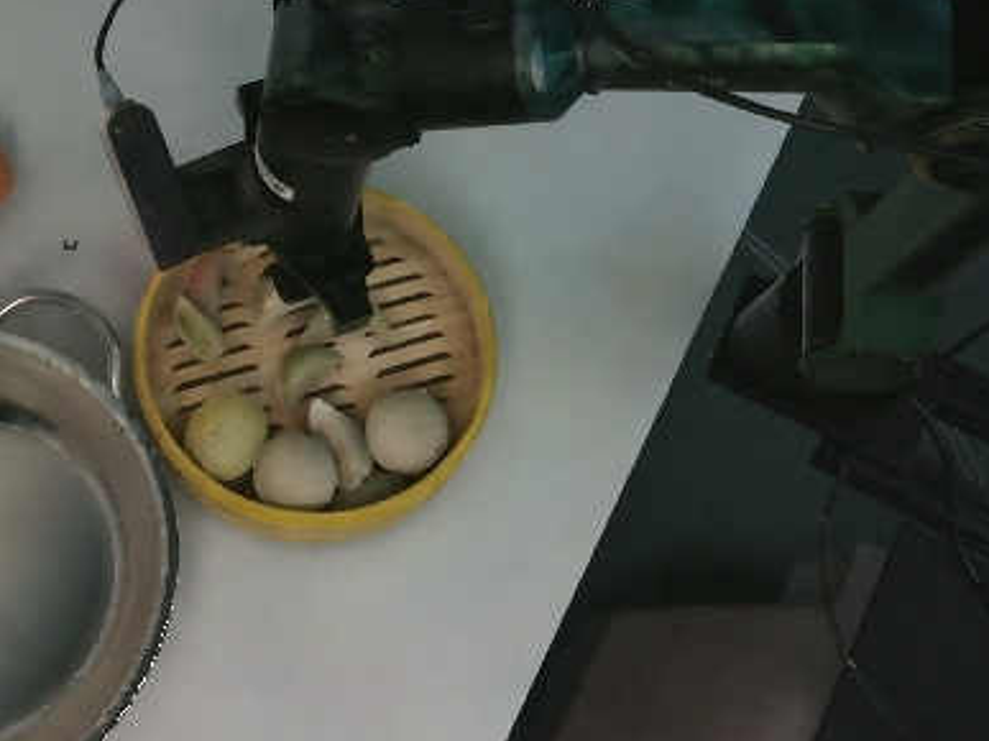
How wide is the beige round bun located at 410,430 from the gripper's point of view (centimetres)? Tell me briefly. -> It measures about 5.1 cm.
